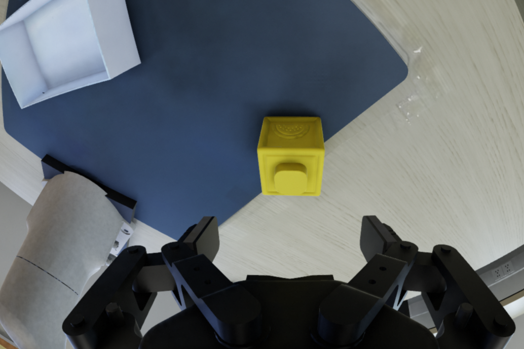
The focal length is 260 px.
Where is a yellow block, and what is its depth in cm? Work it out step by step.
Pixel: (292, 144)
Endpoints: (257, 155), (324, 156)
Span in pixels = sqrt((324 - 257)^2 + (156 - 155)^2) = 67 px
Real span ≈ 5.1 cm
Distance from the camera = focal length * real span / span in pixels = 260 * 5.1 / 67 = 19.8 cm
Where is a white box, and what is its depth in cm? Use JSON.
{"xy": [70, 31], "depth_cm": 16.0}
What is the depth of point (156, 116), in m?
0.23
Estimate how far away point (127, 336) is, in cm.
6.2
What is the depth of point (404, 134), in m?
0.23
